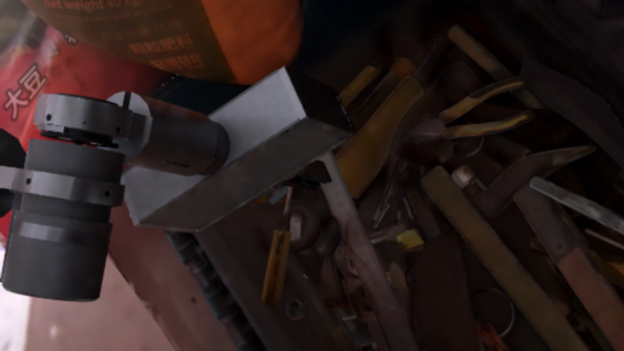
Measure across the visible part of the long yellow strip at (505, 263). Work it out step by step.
Actual size: about 2.6 cm
Edges: (493, 274), (515, 256)
Apparent size = sqrt((515 - 493)^2 + (274 - 256)^2) = 28 px
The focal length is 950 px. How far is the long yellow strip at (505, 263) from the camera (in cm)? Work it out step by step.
Distance = focal length * actual size / apparent size = 950 * 2.6 / 28 = 88.2 cm
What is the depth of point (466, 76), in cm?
96.6
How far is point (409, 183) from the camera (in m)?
0.93
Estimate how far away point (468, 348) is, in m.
0.84
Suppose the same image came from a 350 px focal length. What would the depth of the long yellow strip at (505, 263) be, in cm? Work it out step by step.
Distance = focal length * actual size / apparent size = 350 * 2.6 / 28 = 32.5 cm
